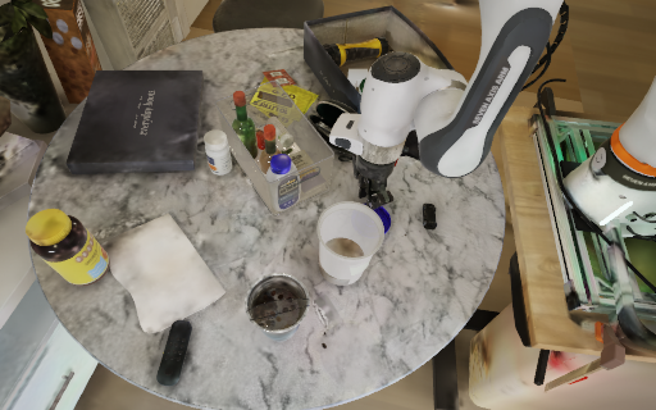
- Before I go further, how long is the translucent plastic tub at column 341, row 222? Round it.
- 6 inches
- Compute the norm of the vector from the white paper napkin at column 164, row 259 to the translucent plastic tub at column 341, row 222. Round it.
- 14 inches
- What's the camera depth reading for the black remote at column 181, row 337? Round it.
- 28 inches
- Planning a pinch grasp on the translucent plastic tub at column 341, row 222: how wide is it? Round it.
- 4 inches
- Of the white paper napkin at column 164, row 259 and the metallic cup at column 270, row 318, which has the smaller depth?
- the metallic cup
- Quick one: depth of the dark grey flat box at column 147, row 113? Round it.
- 38 inches
